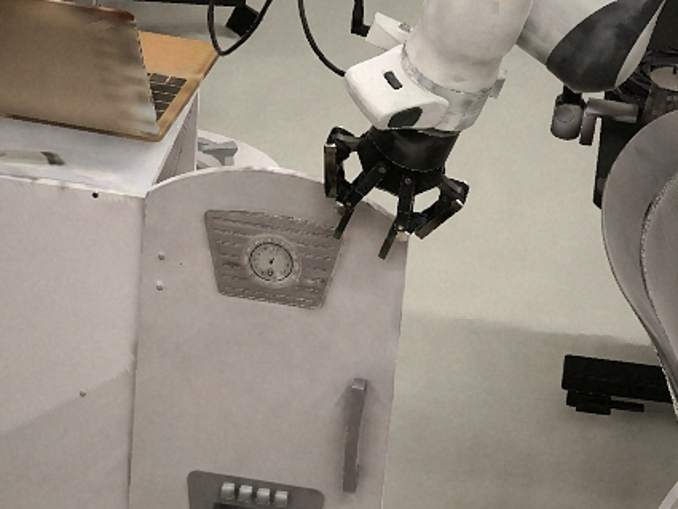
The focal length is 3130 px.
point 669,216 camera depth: 284 centimeters
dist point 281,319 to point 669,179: 41 centimeters
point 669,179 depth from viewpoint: 285 centimeters
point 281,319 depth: 300 centimeters
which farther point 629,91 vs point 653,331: point 629,91
